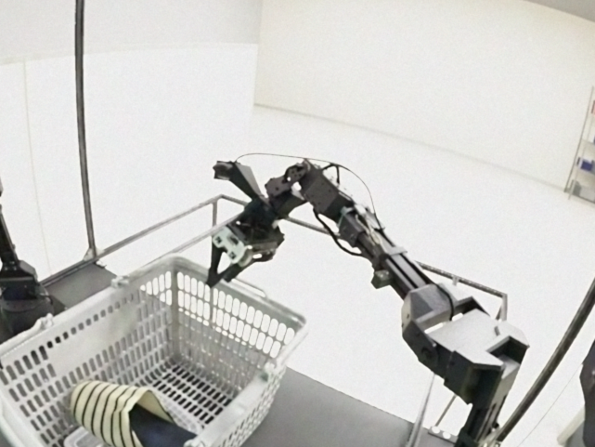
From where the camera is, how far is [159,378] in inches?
30.27

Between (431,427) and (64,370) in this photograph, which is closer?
(64,370)

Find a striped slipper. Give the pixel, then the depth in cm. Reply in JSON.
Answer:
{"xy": [135, 418], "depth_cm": 57.8}

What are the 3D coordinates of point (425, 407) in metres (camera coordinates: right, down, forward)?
(0.290, 0.398, 0.792)

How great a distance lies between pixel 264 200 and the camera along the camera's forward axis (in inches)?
22.84

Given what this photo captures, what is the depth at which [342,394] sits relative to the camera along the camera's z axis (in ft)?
2.700

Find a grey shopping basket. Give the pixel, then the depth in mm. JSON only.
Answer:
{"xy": [15, 419], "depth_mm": 370}

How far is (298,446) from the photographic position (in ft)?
2.253

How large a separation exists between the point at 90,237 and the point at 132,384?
0.538 meters

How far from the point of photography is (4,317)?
0.749 m

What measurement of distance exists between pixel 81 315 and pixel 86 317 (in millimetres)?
13

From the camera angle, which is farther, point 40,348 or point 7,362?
point 40,348

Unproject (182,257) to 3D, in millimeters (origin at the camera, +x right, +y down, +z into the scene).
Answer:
(-224, 67, 758)

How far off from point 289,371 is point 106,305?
438 millimetres

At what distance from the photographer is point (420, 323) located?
36.4 cm

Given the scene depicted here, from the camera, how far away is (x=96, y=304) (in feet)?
1.997

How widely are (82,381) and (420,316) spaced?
1.927ft

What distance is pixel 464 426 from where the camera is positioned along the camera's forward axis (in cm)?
34.2

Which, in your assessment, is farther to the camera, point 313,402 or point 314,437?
point 313,402
